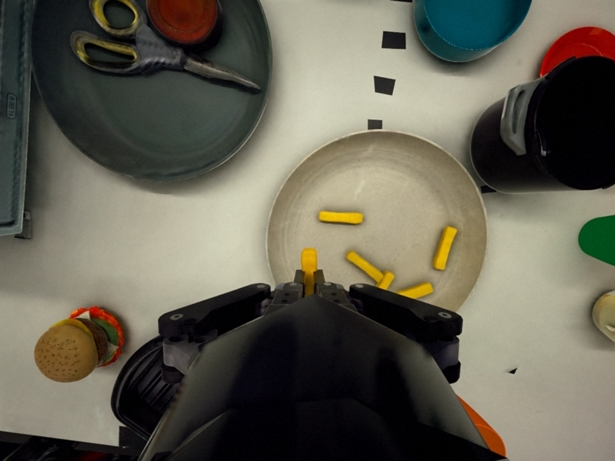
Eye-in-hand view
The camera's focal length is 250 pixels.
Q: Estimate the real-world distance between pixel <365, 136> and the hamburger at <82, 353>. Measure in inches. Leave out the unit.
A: 15.5
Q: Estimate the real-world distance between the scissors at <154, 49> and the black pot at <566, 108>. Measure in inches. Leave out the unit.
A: 17.8
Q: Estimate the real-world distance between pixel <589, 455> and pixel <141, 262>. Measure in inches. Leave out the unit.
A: 26.6
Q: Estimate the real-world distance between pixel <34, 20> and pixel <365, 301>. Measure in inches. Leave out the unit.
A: 16.4
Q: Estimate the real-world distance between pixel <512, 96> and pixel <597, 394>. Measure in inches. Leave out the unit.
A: 16.8
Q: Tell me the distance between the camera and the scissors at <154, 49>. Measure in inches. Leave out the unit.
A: 10.7
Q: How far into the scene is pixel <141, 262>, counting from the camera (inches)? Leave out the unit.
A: 12.5
